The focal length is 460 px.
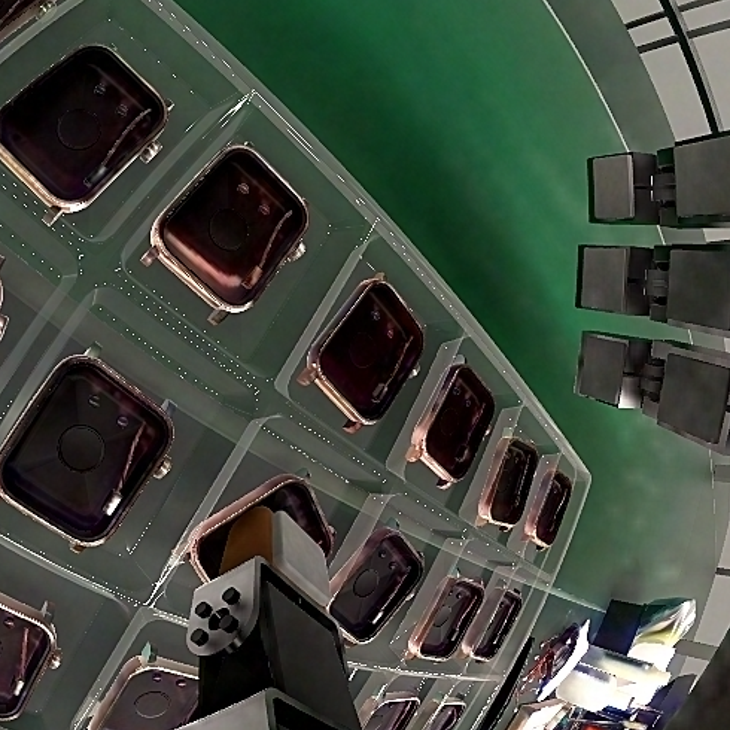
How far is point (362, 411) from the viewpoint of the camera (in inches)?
6.44

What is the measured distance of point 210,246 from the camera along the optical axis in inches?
4.94

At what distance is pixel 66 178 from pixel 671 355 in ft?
0.681

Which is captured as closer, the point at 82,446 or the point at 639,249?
the point at 82,446

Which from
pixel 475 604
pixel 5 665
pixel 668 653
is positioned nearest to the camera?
pixel 5 665

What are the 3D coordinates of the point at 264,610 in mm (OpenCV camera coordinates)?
(-20, 53, 89)

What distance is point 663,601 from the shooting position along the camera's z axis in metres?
0.374

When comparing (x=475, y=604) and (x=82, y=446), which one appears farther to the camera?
(x=475, y=604)

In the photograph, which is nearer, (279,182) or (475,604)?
(279,182)

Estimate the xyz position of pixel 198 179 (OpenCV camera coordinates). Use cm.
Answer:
(-4.5, -5.1, 11.3)

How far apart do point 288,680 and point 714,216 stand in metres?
0.179

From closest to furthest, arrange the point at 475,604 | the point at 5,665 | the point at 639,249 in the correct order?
the point at 5,665
the point at 639,249
the point at 475,604

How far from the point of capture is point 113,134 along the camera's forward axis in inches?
4.05

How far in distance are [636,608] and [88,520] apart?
0.510m

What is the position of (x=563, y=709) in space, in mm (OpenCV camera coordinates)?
(196, 330, 329)

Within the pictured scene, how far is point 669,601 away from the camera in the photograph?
0.366m

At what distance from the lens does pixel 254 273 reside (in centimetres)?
13.0

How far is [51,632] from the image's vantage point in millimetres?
90

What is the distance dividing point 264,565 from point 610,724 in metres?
0.472

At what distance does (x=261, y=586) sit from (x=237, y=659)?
0.068 feet

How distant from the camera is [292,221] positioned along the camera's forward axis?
0.141 metres

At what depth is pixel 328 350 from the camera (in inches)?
6.08

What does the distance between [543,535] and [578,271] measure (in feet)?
0.549
